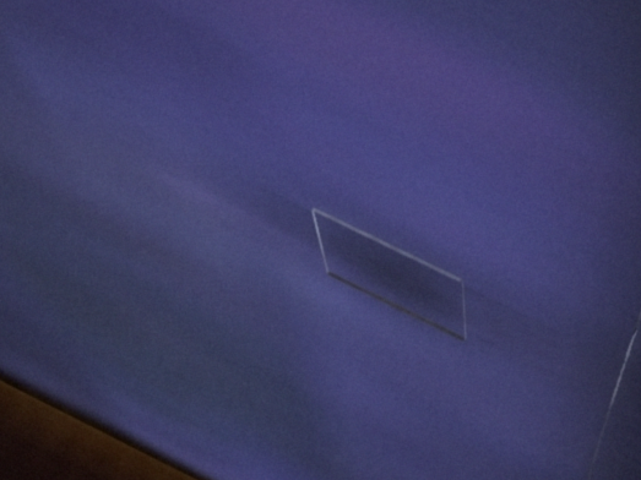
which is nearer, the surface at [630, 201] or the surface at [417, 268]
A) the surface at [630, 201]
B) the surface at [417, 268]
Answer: A) the surface at [630, 201]
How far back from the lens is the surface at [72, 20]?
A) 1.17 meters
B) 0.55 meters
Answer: A) 1.17 meters
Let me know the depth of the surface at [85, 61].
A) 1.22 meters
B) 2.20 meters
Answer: A) 1.22 meters
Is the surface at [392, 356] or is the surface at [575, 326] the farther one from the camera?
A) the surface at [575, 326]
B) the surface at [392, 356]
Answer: B) the surface at [392, 356]
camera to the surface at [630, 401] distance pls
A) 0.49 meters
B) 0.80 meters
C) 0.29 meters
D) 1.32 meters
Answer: D) 1.32 meters
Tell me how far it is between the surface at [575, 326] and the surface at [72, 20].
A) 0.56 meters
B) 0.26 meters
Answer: B) 0.26 meters
